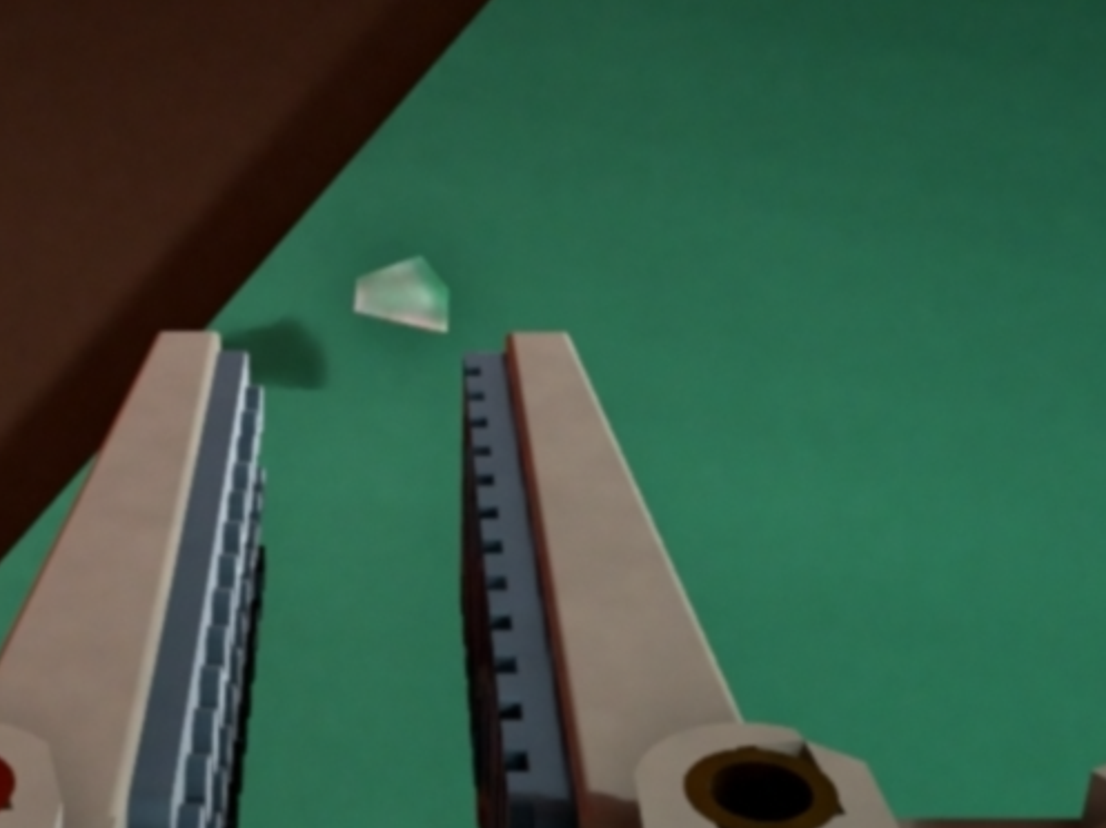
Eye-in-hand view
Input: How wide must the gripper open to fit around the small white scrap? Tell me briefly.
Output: 1.0 centimeters
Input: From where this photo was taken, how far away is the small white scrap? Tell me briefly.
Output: About 22.6 centimeters from the camera.
